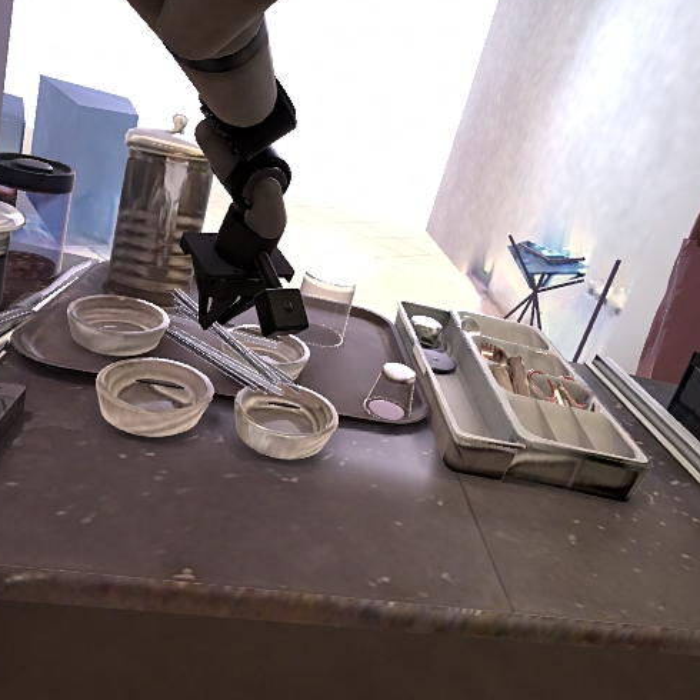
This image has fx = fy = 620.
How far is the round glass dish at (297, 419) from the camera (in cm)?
60.8
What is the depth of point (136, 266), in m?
0.781
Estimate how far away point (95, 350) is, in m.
0.658
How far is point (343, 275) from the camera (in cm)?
87.6
